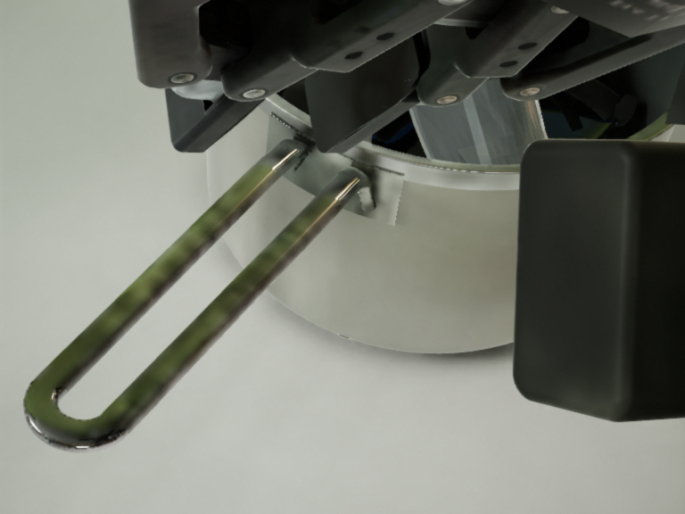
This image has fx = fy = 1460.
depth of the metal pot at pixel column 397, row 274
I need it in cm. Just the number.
46
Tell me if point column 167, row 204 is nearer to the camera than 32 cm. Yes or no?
No
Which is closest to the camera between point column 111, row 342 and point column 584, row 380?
point column 584, row 380
